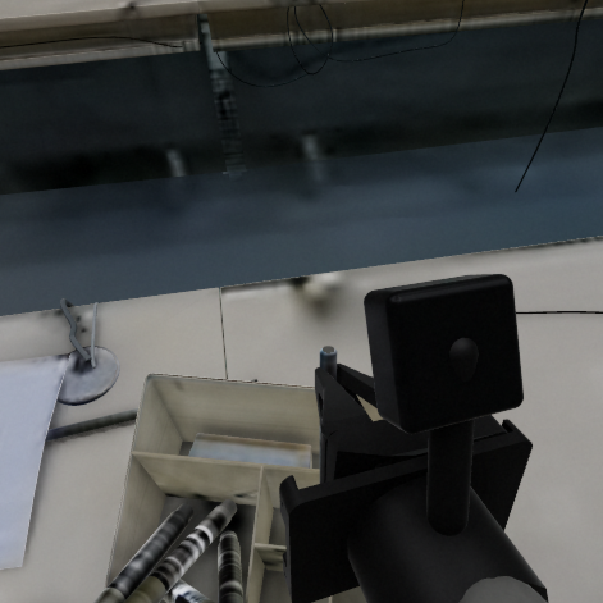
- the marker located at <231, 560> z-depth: 38.2 centimeters.
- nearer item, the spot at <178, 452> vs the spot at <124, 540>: The spot at <124, 540>.
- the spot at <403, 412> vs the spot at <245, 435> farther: The spot at <245, 435>.
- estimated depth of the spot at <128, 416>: 50.4 centimeters.
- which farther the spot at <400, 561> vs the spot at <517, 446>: The spot at <517, 446>.
